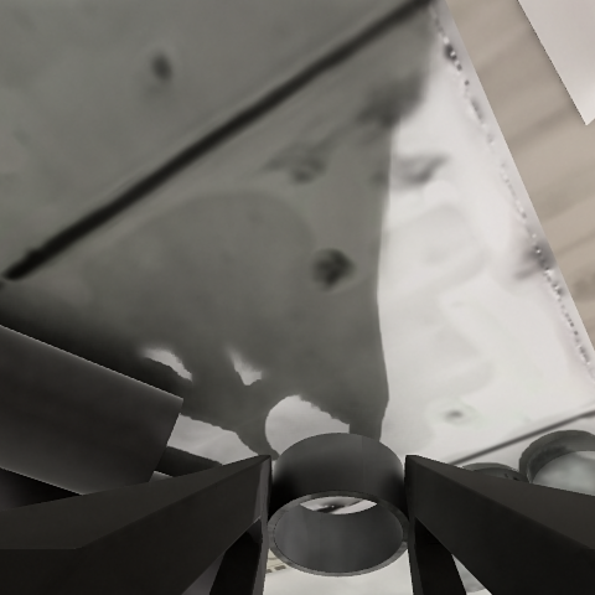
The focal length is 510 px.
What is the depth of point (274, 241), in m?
0.096
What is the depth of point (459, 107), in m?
0.084
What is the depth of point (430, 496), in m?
0.080
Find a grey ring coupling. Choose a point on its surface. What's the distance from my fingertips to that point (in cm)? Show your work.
Where the fingertips would meet: at (338, 485), depth ≈ 10.8 cm
Grey ring coupling: at (342, 554), depth ≈ 11.3 cm
Ahead = object depth - fingertip depth = 11.3 - 10.8 = 0.5 cm
Right of the fingertips ≈ 0.1 cm
Down from the fingertips ≈ 1.7 cm
Straight-line distance = √(ahead² + right² + down²) = √(0.5² + 0.1² + 1.7²) = 1.8 cm
